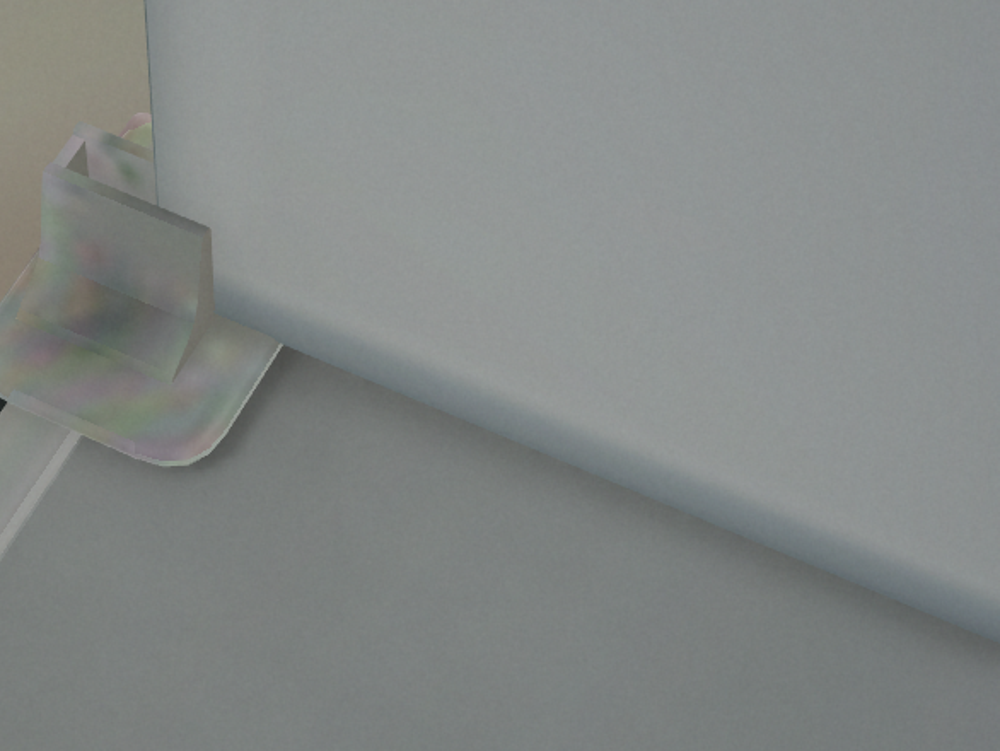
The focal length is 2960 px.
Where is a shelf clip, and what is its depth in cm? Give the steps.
Location: (159, 379)
Edges: (22, 269), (260, 377)
Apparent span = √((260 - 22)² + (377 - 269)²) = 261 px
Actual span ≈ 3.8 cm
Depth = focal length × actual span / apparent span = 2960 × 3.8 / 261 = 43.1 cm
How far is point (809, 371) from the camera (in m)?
0.358
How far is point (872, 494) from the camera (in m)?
0.371
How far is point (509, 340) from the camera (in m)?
0.383
